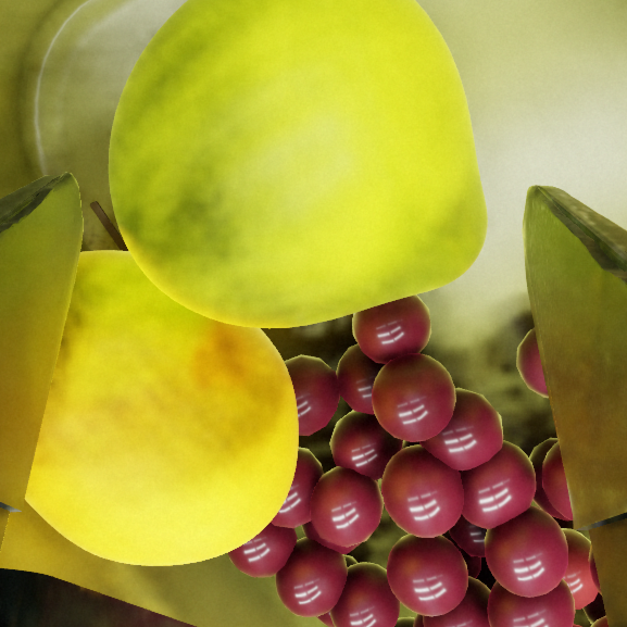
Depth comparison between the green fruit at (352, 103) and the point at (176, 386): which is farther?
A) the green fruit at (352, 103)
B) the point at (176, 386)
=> B
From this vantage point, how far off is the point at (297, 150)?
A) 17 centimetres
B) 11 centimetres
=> B
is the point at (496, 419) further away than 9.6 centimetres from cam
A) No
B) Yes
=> B
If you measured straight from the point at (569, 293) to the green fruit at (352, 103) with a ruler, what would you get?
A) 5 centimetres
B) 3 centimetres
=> A
